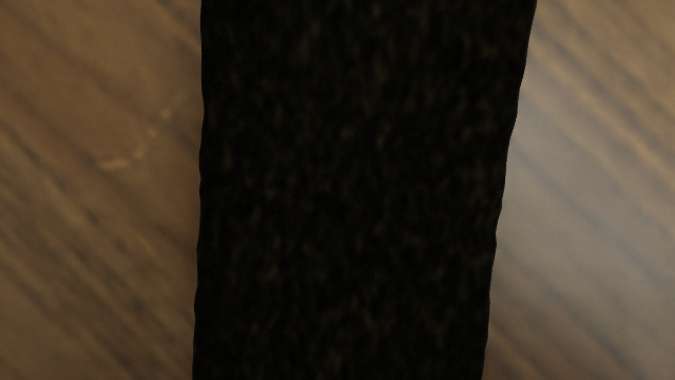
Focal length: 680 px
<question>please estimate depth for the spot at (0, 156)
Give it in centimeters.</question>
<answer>11.6 cm</answer>
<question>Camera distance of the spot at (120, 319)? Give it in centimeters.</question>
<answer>11.6 cm</answer>
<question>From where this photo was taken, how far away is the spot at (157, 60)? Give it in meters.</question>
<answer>0.116 m</answer>
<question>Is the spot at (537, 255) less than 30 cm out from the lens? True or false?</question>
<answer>true</answer>
